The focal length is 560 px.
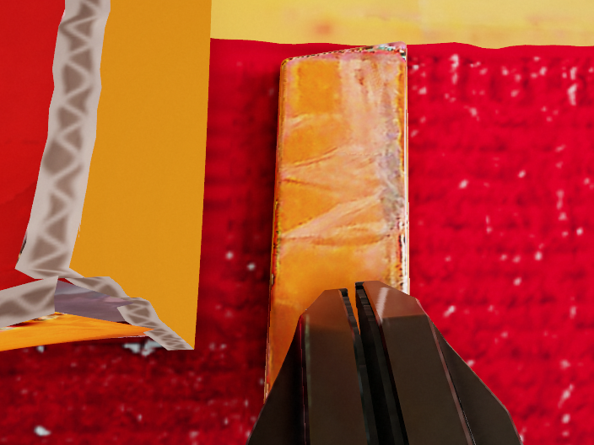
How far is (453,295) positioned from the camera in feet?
0.381

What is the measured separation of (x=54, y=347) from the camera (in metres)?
0.117

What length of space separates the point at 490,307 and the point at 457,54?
0.195ft

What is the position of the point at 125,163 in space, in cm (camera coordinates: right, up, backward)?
(-2.2, 0.7, -7.3)

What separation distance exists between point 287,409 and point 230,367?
0.042 m

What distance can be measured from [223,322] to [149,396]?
2.0 cm

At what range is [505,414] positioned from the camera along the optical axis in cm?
6.8

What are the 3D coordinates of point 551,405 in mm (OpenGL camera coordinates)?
(53, -38, -110)

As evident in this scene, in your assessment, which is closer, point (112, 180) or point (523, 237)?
point (112, 180)

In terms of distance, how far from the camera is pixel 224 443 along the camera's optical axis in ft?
0.364

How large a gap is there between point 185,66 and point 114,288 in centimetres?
5.1

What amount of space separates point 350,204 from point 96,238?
0.062 m

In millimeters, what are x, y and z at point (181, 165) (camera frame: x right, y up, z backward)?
(-20, 10, -102)

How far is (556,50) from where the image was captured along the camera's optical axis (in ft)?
0.421

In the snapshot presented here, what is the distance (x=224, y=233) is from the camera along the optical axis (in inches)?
4.76

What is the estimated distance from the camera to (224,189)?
0.123m

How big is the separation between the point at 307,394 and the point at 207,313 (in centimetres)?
5.3

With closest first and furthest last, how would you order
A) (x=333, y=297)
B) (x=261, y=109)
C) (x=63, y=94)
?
(x=63, y=94), (x=333, y=297), (x=261, y=109)

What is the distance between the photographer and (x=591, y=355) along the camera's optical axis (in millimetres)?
112

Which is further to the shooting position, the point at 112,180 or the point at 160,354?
the point at 160,354

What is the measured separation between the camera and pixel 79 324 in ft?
0.228

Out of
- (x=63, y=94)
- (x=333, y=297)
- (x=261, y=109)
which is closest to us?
(x=63, y=94)
